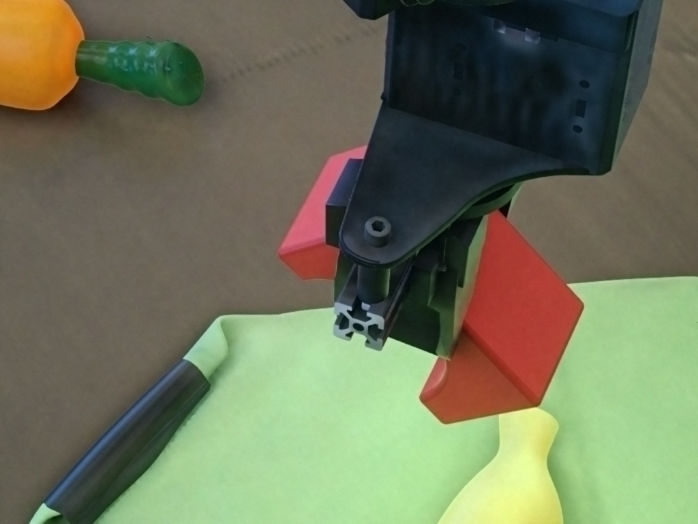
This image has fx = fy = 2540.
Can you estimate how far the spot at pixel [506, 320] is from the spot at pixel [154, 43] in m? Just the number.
0.152
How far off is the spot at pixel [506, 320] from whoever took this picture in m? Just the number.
0.538
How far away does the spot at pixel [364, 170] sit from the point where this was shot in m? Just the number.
0.478
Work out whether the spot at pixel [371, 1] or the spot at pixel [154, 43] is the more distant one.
spot at pixel [154, 43]
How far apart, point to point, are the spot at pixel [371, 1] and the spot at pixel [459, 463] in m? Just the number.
0.216
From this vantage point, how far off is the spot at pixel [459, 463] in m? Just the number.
0.627
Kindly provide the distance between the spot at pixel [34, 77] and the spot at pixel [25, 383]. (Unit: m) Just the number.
0.077
